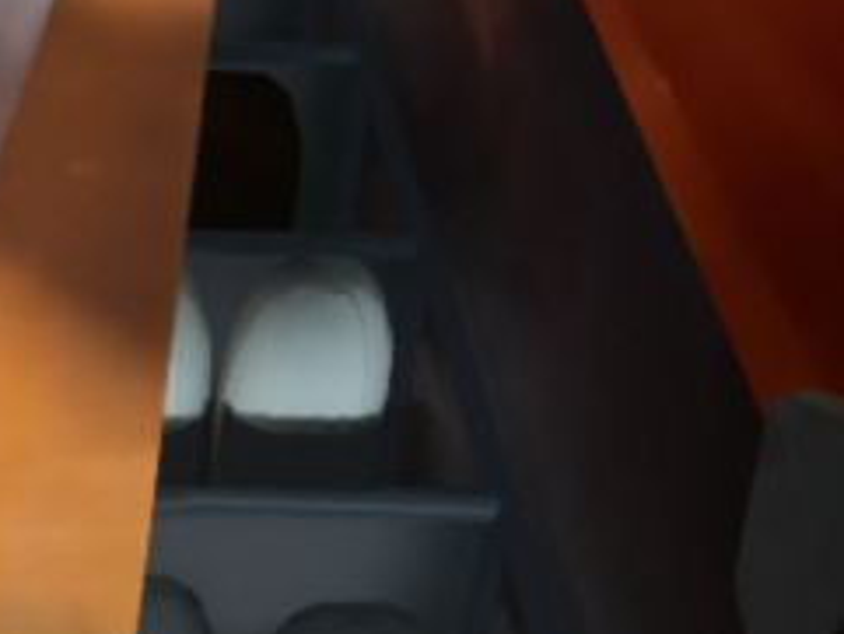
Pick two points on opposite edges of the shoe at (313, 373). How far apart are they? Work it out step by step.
Real span ≈ 8.0 cm
Endpoints: (220, 369), (387, 377)
Span in the image = √((387 - 220)² + (377 - 369)²) = 167 px
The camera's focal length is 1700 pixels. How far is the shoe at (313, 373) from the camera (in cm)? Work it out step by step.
Distance = focal length × real span / span in the image = 1700 × 8.0 / 167 = 81.4 cm
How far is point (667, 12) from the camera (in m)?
0.379
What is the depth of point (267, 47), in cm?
89.5
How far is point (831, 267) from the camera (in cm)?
31.0
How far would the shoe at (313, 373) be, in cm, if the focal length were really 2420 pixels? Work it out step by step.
Distance = focal length × real span / span in the image = 2420 × 8.0 / 167 = 115.9 cm
